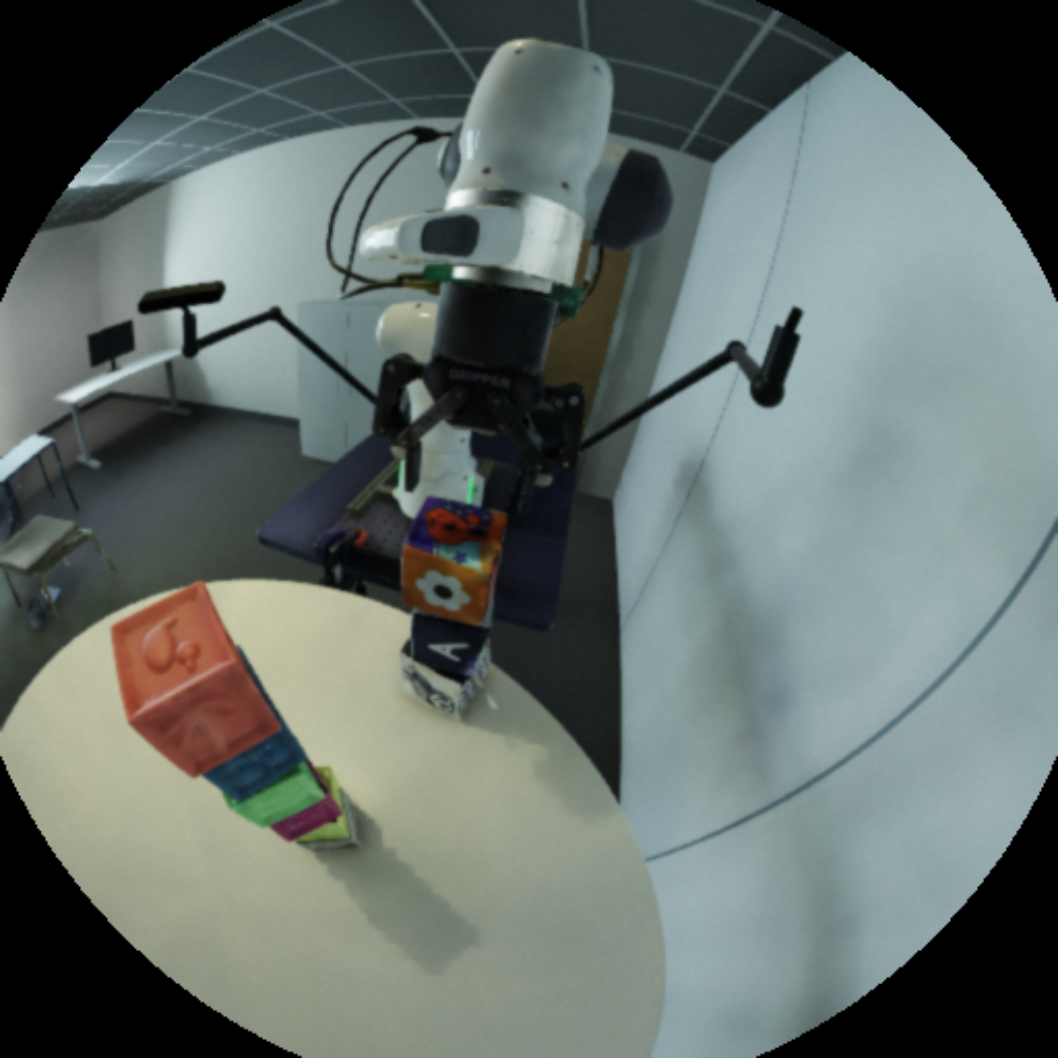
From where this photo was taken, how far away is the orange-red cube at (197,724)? 10.5 cm
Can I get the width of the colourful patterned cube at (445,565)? 7.9 cm
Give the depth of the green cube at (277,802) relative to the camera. 16.8 cm
